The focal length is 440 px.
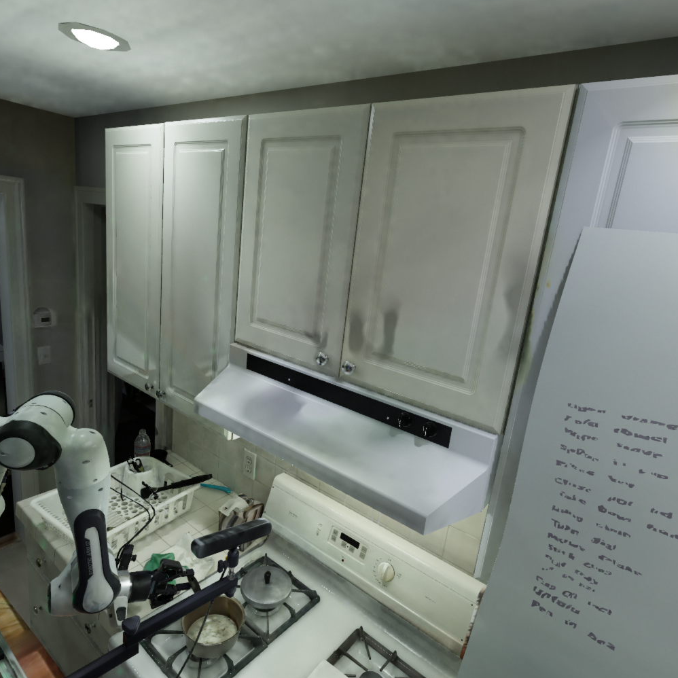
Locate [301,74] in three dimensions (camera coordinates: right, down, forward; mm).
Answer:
(-109, -769, 1275)

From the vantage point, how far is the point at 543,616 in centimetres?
76.5

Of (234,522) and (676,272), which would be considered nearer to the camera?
(676,272)

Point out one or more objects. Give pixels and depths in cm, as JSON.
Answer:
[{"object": "round metal lid", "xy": [269, 595], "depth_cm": 129.8}, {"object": "burner grate", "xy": [257, 640], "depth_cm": 118.7}, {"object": "cabinet door", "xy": [454, 251], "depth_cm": 82.6}]

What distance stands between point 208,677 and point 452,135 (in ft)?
4.53

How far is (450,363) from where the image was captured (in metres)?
0.86

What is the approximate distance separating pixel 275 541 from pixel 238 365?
734 millimetres

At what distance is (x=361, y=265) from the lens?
37.67 inches

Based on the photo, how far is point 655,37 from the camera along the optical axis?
84.4cm

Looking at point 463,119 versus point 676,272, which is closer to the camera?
point 676,272

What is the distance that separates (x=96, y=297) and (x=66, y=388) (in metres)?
0.59

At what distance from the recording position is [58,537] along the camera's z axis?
1.49 metres

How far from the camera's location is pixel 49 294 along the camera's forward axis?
7.980 feet

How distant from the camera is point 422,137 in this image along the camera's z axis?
0.84 meters

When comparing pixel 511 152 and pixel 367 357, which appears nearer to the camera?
pixel 511 152

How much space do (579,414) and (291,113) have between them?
880 millimetres

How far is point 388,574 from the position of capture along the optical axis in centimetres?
123.6

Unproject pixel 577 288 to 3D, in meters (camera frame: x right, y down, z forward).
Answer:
(0.380, -0.081, 0.699)
